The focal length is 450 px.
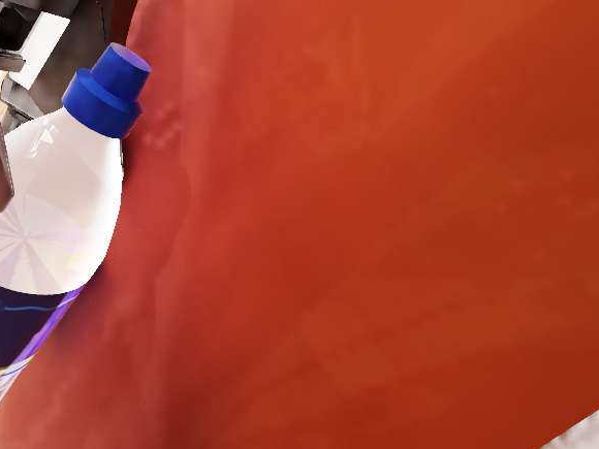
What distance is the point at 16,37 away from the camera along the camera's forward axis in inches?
9.56

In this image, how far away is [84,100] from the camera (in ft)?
0.596

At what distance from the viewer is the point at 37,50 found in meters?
0.572

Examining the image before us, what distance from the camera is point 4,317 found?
0.203 meters

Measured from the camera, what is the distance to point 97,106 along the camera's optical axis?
0.182 meters

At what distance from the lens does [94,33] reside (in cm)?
23.3

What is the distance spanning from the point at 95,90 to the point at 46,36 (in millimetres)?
479

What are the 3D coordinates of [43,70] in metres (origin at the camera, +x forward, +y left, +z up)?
(0.247, 0.146, 0.087)

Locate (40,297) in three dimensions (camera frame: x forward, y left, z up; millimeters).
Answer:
(206, 124, -35)

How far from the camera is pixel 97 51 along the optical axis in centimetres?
23.4

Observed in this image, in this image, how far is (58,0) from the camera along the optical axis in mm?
223

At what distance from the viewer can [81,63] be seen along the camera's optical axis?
0.238m

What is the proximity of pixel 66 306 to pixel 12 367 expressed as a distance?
0.159 feet

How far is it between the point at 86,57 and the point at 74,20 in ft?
0.068

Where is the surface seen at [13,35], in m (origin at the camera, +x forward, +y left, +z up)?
(0.243, 0.161, 0.105)

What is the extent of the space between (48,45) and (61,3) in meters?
0.412
